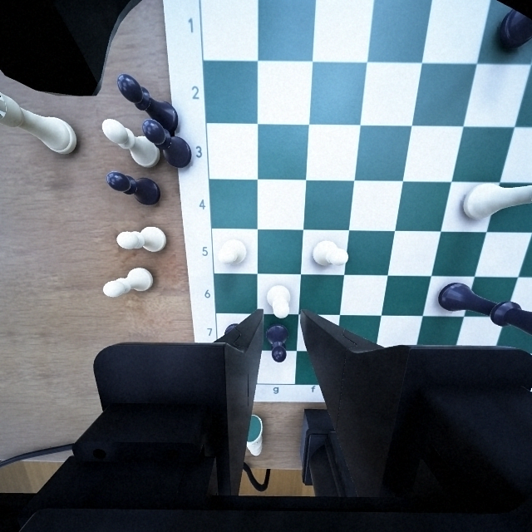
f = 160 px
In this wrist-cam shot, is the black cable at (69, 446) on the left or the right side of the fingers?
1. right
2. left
2. left
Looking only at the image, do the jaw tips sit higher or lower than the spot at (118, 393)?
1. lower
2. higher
2. higher
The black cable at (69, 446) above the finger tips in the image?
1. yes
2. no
2. no
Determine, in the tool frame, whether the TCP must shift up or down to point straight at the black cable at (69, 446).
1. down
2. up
1. down
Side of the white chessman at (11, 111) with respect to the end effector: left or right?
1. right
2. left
2. left
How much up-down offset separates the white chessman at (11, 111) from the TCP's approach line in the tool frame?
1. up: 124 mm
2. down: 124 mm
1. up: 124 mm
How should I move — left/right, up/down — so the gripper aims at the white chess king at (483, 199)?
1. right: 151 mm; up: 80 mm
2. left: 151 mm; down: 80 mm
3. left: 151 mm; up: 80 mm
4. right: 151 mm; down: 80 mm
1. right: 151 mm; up: 80 mm
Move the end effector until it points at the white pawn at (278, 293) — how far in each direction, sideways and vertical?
left: 1 mm; up: 6 mm
